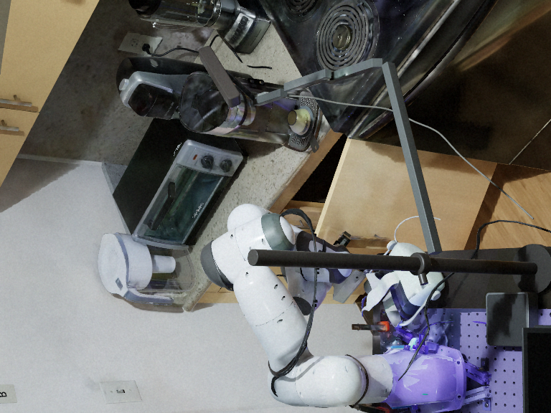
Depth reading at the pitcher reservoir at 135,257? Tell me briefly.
Somewhere near 2.89 metres.
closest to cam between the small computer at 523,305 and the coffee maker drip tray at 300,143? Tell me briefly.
Looks like the small computer.
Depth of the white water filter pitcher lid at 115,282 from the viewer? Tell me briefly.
Maybe 2.90 metres.
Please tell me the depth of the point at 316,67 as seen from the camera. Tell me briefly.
About 2.58 metres from the camera.
